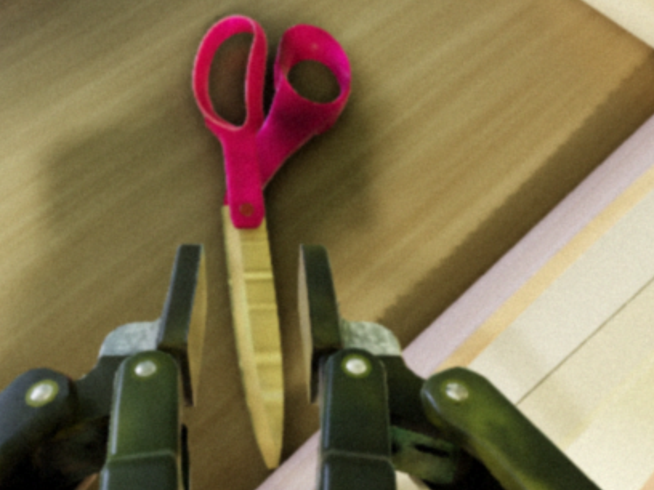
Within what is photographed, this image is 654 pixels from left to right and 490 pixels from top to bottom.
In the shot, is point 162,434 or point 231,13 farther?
point 231,13

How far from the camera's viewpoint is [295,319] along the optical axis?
0.781 feet

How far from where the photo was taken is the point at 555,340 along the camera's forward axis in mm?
256

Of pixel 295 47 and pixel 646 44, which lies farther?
pixel 646 44

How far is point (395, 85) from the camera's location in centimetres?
28.8

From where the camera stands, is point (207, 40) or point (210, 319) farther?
point (207, 40)

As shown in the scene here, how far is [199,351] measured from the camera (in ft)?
0.45

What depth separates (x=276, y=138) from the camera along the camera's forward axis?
255mm

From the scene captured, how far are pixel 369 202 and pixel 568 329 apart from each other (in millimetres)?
101

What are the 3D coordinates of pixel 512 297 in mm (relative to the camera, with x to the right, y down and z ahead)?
(68, 19, 216)

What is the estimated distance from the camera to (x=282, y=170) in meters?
0.26

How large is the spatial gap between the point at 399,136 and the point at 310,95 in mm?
51

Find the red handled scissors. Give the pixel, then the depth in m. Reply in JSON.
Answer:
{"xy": [262, 365], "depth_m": 0.226}

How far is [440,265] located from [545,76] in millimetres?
126

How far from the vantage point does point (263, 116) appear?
27.3 cm

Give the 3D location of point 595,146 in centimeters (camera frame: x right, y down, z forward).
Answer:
(13.1, -5.0, 28.5)

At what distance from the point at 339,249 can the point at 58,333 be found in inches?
5.02

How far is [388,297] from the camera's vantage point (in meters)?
0.25
